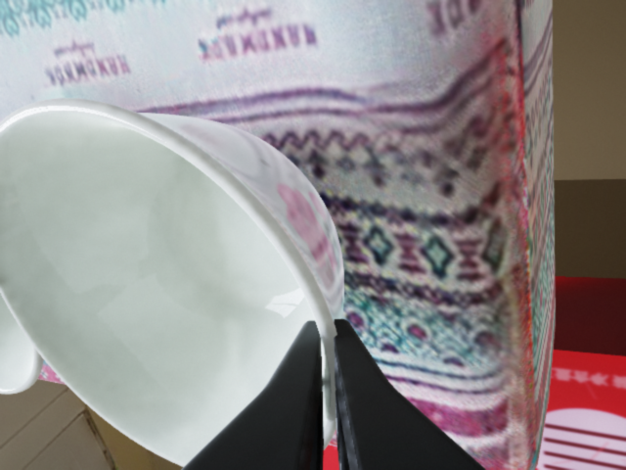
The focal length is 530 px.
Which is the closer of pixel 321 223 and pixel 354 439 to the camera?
pixel 354 439

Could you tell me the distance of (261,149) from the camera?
12.5cm

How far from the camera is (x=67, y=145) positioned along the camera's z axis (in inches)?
5.11

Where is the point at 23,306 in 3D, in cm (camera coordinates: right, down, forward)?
(-8.5, 2.1, 15.5)

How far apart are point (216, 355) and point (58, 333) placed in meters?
0.05

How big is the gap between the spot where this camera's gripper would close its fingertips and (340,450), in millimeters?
25

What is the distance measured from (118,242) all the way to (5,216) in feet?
0.12

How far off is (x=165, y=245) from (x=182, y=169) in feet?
0.10

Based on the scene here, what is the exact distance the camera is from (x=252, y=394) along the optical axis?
158 mm

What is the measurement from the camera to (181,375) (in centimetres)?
16.9

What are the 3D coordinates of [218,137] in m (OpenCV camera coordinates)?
(-0.020, -0.021, 0.115)

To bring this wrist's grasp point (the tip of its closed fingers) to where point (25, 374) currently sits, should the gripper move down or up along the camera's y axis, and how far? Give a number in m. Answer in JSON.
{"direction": "down", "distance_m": 0.028}

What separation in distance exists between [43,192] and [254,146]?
0.206ft

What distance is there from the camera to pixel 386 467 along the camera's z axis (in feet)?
0.20

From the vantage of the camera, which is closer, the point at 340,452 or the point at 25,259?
the point at 340,452

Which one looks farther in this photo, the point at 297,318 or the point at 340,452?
the point at 297,318

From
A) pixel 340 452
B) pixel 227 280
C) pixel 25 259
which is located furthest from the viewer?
pixel 227 280

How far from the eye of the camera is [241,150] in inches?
4.53

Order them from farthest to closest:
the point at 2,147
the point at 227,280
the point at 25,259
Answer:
the point at 227,280
the point at 25,259
the point at 2,147

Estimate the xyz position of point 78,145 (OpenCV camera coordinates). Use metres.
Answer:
(-0.059, -0.022, 0.132)

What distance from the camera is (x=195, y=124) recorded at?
0.383 ft

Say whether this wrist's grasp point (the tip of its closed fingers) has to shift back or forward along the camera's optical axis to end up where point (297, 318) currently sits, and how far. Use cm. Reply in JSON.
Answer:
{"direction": "forward", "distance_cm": 4.6}

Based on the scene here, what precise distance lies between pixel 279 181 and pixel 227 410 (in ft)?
0.26

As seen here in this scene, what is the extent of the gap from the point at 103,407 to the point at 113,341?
0.02 m

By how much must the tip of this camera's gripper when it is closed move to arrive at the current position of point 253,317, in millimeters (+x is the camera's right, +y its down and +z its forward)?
(-23, 4, 57)

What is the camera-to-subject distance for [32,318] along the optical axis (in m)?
0.16

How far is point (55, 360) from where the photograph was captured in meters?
0.16
